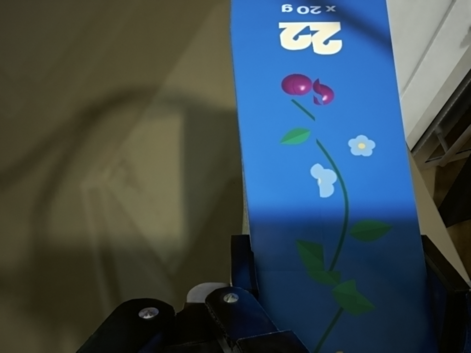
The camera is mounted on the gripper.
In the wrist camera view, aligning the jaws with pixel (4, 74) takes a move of 8.2 in left and 1.3 in up.
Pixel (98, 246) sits 8.9 in from the gripper's fingertips.
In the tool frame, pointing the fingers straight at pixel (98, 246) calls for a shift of 4.8 in left and 2.9 in down.
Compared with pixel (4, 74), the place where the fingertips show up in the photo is lower.
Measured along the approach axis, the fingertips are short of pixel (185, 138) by 8.8 in.
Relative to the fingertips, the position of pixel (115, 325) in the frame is lower.
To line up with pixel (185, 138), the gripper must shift left.
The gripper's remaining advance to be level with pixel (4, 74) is 10.4 in.
